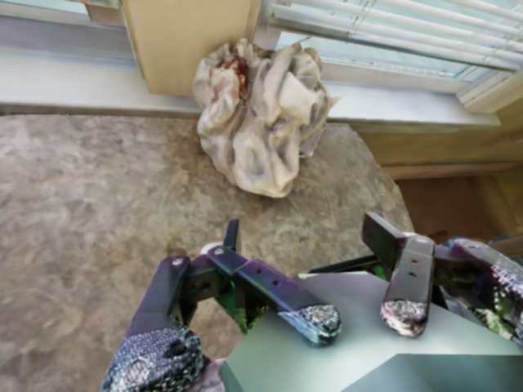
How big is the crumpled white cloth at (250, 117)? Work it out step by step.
True span ≈ 16.1 cm
Edges: (222, 172), (288, 44)
Span in the image = √((288 − 222)² + (172 − 44)²) = 144 px
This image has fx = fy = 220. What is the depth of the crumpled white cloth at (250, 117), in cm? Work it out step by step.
Distance from the camera = focal length × true span / span in the image = 220 × 16.1 / 144 = 24.6 cm
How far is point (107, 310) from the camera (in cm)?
21.0
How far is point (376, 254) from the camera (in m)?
0.138
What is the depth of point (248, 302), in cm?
8.9
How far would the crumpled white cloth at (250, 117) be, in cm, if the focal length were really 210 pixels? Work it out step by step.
Distance from the camera = focal length × true span / span in the image = 210 × 16.1 / 144 = 23.5 cm
